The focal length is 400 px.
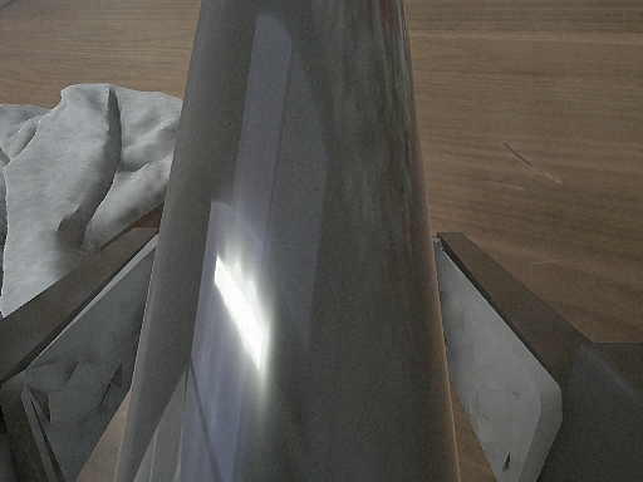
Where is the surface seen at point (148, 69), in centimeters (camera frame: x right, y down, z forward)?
(-15.1, -15.0, 35.2)

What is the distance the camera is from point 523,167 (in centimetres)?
20.8

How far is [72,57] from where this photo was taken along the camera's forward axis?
399mm

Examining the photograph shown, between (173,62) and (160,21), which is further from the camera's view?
(160,21)

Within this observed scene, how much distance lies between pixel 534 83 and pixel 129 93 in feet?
0.813

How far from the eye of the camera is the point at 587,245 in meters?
0.175

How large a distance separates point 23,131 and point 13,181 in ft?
0.181

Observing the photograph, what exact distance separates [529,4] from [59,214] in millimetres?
336

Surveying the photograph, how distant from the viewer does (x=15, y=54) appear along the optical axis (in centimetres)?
43.1

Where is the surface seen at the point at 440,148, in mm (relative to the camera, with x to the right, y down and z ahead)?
(67, -52, 227)

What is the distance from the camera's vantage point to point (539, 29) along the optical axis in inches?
10.84

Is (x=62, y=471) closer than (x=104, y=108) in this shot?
Yes

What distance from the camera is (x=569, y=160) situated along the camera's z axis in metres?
0.205

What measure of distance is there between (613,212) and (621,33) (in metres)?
0.152

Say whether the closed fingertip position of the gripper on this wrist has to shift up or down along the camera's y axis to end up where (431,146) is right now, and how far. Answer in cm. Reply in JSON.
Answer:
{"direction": "up", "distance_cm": 6.0}

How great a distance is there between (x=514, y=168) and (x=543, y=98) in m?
0.061

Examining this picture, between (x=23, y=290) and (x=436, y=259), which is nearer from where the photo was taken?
(x=436, y=259)

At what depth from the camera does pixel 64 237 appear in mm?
177

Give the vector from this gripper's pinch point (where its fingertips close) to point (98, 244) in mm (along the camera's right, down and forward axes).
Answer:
(-101, -4, 116)

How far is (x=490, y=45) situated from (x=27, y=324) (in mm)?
310

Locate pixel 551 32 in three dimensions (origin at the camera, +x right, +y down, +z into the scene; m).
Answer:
(0.155, -0.141, 0.271)

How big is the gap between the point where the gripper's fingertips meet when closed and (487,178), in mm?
166

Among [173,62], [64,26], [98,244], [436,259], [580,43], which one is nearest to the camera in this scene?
[436,259]

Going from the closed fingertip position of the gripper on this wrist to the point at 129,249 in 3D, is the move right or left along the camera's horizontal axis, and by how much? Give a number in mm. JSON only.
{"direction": "left", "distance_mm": 25}

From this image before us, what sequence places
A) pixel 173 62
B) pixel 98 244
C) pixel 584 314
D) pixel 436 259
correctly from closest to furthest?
pixel 436 259
pixel 584 314
pixel 98 244
pixel 173 62

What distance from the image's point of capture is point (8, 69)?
41.2cm

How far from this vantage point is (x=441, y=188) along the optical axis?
0.210 m
